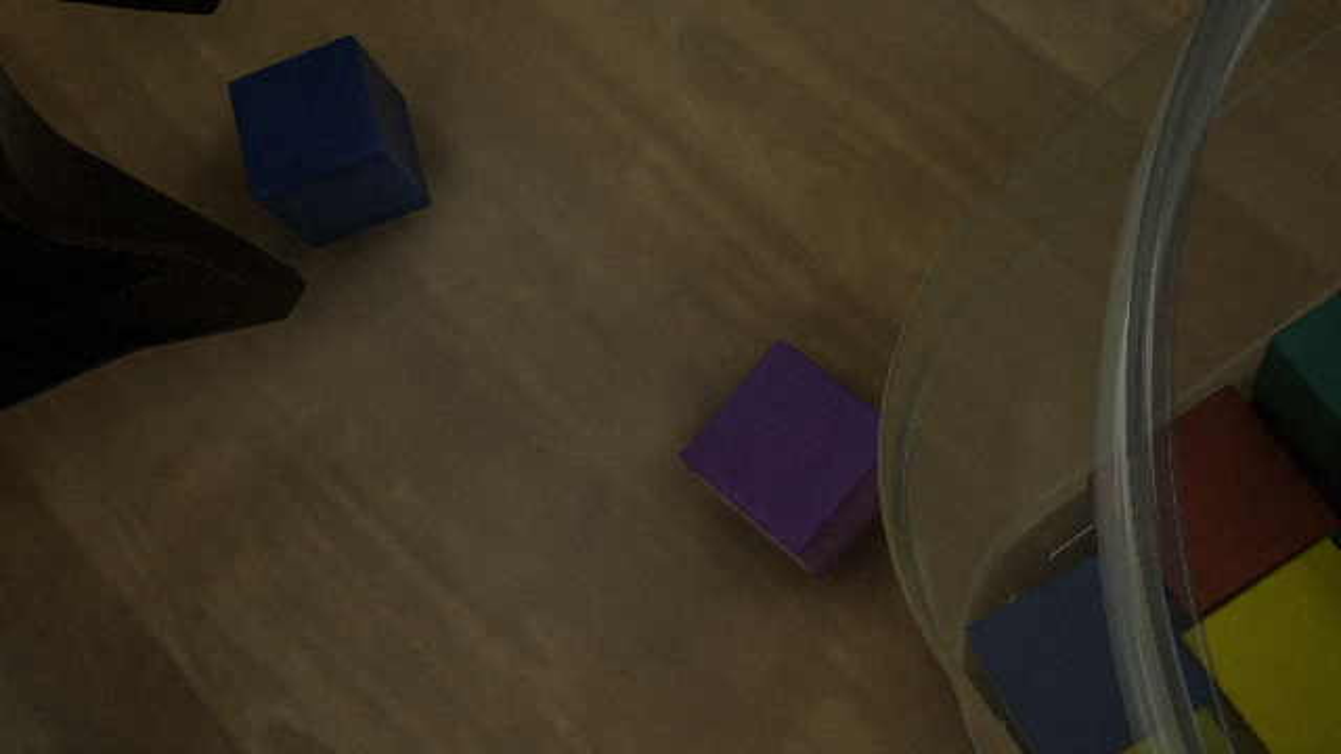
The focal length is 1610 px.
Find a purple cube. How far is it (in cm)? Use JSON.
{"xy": [803, 459], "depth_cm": 25.2}
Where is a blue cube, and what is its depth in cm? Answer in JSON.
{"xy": [332, 153], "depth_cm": 28.7}
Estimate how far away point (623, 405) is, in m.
0.289
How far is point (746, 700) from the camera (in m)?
0.269
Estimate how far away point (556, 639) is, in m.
0.279
